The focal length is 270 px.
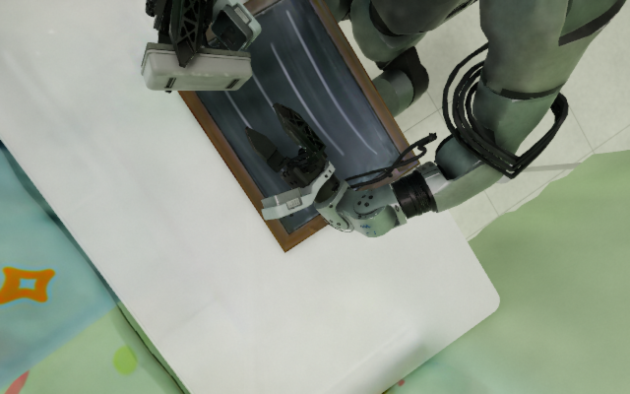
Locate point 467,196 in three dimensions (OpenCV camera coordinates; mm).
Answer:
(189, -1, 339)

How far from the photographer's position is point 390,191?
0.355 meters

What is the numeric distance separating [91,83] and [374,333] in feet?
2.172

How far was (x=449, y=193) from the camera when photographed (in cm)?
33.2

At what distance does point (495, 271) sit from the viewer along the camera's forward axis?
0.648 metres

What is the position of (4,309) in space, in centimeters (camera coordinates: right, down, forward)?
(-37.6, 13.6, 33.0)

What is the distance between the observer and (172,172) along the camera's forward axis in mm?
469

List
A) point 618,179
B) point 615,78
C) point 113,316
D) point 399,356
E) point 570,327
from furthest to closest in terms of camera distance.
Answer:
1. point 615,78
2. point 618,179
3. point 399,356
4. point 113,316
5. point 570,327

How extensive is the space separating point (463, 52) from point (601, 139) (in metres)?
0.854

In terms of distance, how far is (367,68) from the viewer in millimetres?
1244

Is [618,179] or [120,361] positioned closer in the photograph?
[120,361]

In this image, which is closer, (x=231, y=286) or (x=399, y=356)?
(x=231, y=286)

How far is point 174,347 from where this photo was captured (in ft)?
1.577

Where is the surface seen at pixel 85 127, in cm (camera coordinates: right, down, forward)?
(-38.2, -11.5, 45.3)

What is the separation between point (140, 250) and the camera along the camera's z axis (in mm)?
469

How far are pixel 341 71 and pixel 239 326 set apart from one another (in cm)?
49.4

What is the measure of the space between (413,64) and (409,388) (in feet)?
2.019

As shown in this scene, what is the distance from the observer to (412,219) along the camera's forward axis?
51.7 cm

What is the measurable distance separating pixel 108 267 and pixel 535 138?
173.6cm

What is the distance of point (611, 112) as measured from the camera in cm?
138.2

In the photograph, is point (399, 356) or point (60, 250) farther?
point (399, 356)

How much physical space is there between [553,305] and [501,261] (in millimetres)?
192

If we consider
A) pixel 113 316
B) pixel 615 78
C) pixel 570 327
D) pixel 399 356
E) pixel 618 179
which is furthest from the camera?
pixel 615 78
